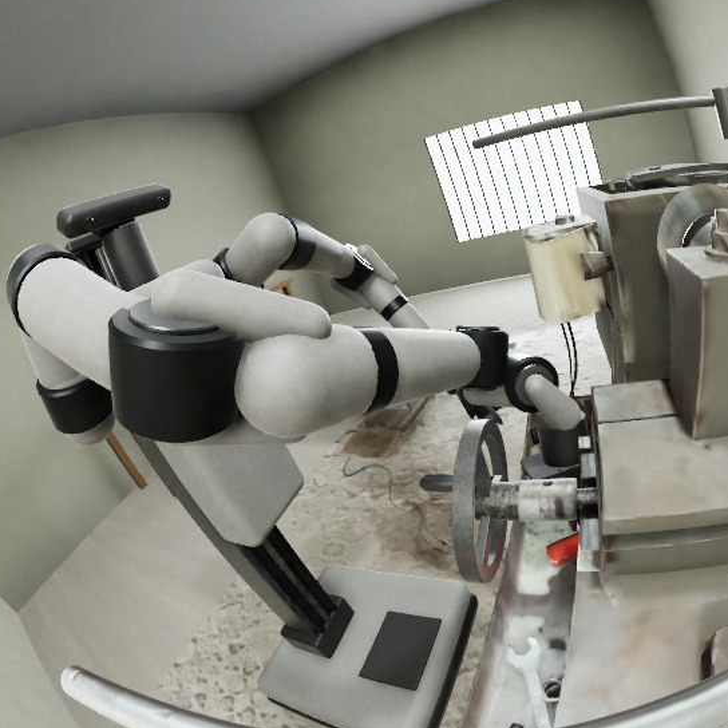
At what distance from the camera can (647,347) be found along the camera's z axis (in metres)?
0.320

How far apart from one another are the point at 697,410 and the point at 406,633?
867mm

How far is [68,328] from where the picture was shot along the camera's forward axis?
20.4cm

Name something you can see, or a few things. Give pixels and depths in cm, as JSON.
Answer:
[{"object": "grey handwheel", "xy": [477, 491], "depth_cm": 28.4}, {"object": "silver open ended spanner", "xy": [530, 657], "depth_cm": 31.6}, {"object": "long grey metal lever", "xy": [655, 106], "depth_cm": 30.3}]

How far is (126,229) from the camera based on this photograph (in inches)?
16.48

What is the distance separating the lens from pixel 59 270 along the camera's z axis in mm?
235

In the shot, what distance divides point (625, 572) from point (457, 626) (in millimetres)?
780

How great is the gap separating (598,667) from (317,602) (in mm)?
800

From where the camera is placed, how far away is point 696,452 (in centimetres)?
17.3

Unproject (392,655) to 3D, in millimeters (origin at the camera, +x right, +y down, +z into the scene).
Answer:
(64, 680, 719)

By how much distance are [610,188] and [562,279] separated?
132mm

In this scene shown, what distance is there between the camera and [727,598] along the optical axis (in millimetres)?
121

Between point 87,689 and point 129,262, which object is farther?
point 129,262

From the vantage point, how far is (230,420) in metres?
0.225

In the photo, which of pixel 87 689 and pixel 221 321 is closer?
pixel 87 689

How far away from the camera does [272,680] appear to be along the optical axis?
2.393 ft

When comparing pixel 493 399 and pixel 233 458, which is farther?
pixel 233 458

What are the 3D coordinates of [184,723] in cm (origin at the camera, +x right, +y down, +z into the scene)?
(-6.1, 11.6, 7.6)
